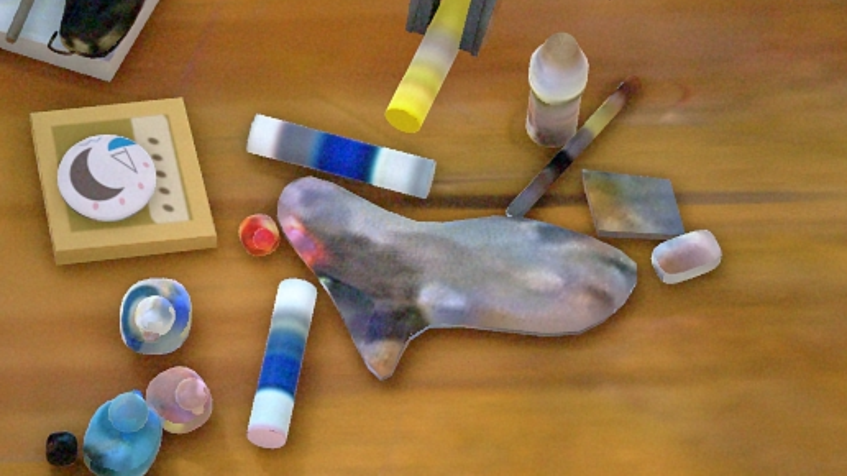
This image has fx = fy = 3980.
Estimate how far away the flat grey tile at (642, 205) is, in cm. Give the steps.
True size ≈ 5.3 cm
Endpoints: (587, 203), (677, 207)
Size in the image = √((677 - 587)² + (207 - 203)²) = 90 px
Distance = focal length · true size / size in the image = 3980 · 5.3 / 90 = 234.4 cm
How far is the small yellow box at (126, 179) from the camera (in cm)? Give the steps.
True size ≈ 9.2 cm
Endpoints: (42, 189), (200, 171)
Size in the image = √((200 - 42)² + (189 - 171)²) = 159 px
Distance = focal length · true size / size in the image = 3980 · 9.2 / 159 = 230.3 cm
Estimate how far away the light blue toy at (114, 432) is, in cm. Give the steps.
True size ≈ 4.3 cm
Endpoints: (85, 432), (162, 432)
Size in the image = 162 - 85 = 77 px
Distance = focal length · true size / size in the image = 3980 · 4.3 / 77 = 222.3 cm
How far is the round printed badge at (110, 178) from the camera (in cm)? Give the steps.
True size ≈ 5.7 cm
Endpoints: (57, 178), (155, 178)
Size in the image = 155 - 57 = 98 px
Distance = focal length · true size / size in the image = 3980 · 5.7 / 98 = 231.5 cm
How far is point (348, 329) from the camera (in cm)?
229.5
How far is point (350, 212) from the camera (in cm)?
232.6
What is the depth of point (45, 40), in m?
2.370
